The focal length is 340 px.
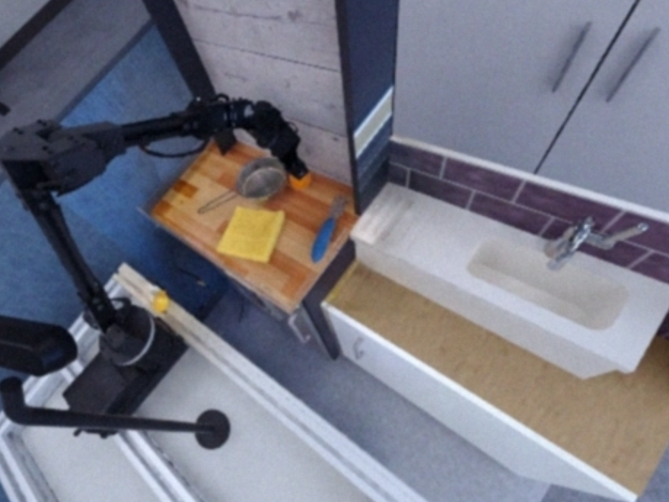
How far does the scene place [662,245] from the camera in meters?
0.497

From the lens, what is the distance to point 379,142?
0.544 metres

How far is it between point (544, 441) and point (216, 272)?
899mm

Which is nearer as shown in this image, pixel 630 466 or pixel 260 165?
pixel 630 466

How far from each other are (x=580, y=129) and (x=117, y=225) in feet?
3.727

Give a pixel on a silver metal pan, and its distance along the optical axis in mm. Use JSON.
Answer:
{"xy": [264, 181], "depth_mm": 687}

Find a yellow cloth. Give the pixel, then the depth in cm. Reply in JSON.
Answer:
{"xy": [257, 229], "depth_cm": 63.0}

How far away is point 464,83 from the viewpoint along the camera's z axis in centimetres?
108.8

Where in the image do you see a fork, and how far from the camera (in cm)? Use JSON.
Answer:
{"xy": [327, 225], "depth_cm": 60.7}

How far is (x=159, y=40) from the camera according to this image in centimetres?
62.2

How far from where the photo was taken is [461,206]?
24.16 inches

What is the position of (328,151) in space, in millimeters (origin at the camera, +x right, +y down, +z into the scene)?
(-25, -164, 606)

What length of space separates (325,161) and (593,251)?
389 mm

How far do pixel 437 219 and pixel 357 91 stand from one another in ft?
0.866

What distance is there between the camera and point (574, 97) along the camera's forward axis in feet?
3.259

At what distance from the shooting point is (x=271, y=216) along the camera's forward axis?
2.096 ft

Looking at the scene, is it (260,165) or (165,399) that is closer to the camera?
(165,399)

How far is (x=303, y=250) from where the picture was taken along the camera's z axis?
60.5 cm

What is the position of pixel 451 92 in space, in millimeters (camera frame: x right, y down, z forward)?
(288, -437, 1128)

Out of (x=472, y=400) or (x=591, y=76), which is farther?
(x=591, y=76)
